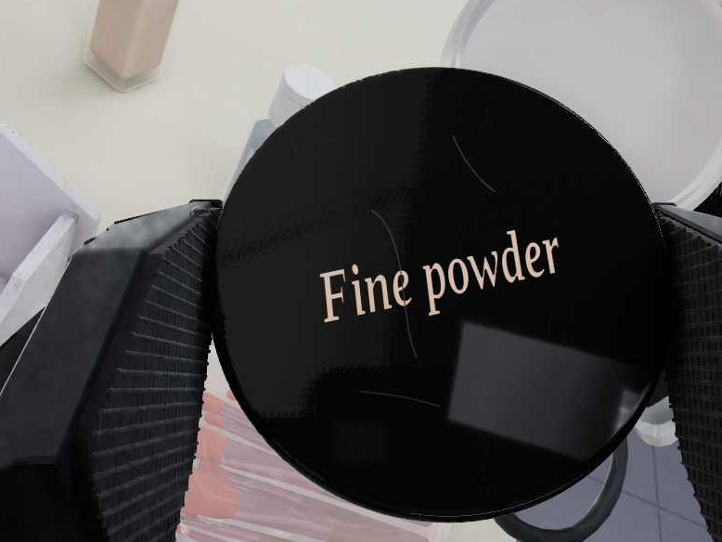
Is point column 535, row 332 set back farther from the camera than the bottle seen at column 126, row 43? No
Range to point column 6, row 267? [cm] About 32.6 cm
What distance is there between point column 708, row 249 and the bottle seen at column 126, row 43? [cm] About 38.7 cm
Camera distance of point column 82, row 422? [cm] About 5.9 cm
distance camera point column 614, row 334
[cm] About 8.9 cm
